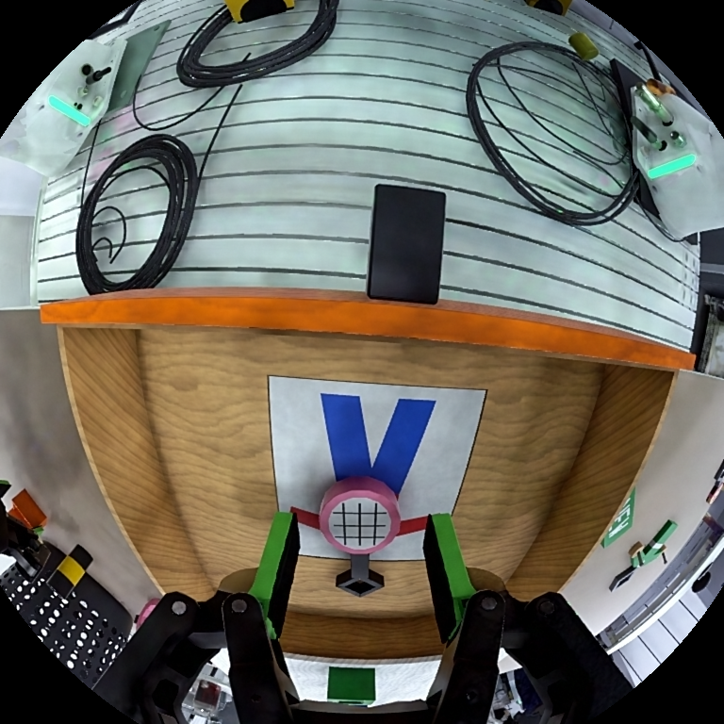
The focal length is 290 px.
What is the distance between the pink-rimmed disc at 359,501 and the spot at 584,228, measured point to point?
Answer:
12.7 in
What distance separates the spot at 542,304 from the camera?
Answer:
9.6 in
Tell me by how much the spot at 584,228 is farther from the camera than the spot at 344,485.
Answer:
4.4 in
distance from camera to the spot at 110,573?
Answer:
7.1 in
